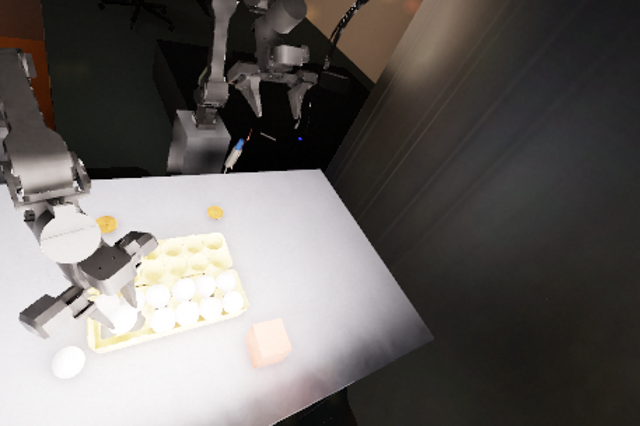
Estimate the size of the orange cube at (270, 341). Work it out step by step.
Real span ≈ 7.8 cm
Endpoints: (248, 348), (288, 337)
Apparent span = sqrt((288 - 248)^2 + (348 - 337)^2) = 41 px
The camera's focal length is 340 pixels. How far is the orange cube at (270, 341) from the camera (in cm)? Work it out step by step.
Depth = focal length * real span / apparent span = 340 * 7.8 / 41 = 64.7 cm
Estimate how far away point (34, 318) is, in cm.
40.9
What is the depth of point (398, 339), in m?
0.78
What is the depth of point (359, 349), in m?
0.72
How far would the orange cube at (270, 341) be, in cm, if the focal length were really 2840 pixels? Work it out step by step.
Depth = focal length * real span / apparent span = 2840 * 7.8 / 41 = 540.3 cm
